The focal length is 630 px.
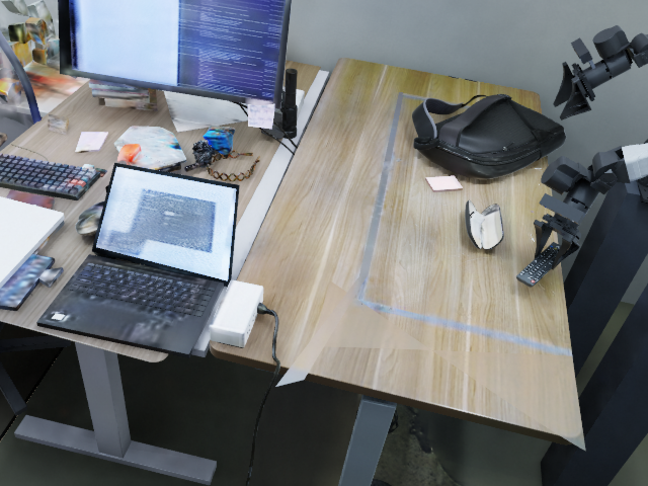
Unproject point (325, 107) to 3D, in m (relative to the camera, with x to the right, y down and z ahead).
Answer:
(0.005, -0.438, 2.051)

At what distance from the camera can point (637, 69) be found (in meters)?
2.190

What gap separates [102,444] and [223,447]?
0.372m

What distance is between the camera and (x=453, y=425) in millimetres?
2201

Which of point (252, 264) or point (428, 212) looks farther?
point (428, 212)

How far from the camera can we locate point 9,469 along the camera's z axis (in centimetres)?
190.6

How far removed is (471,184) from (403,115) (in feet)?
1.313

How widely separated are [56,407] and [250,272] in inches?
42.98

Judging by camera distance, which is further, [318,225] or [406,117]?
[406,117]

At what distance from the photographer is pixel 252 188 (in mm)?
1770

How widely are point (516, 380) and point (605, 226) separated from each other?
91.6 centimetres

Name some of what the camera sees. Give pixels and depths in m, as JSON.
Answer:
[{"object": "black backpack", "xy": [517, 130], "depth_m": 1.943}, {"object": "black tv remote", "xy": [531, 277], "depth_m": 1.430}, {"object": "white power strip", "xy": [243, 307], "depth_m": 1.274}, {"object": "black keyboard", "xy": [73, 188], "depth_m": 1.654}, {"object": "flat blue patterned slab", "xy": [7, 301], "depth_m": 1.343}, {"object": "black laptop", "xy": [172, 222], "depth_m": 1.442}]

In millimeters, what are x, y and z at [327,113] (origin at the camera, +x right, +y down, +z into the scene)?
(11, -412, 2022)

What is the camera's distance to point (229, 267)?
4.747 ft

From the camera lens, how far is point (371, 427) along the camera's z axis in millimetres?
1301

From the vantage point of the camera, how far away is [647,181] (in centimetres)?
186.5

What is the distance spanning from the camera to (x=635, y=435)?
68.80 inches
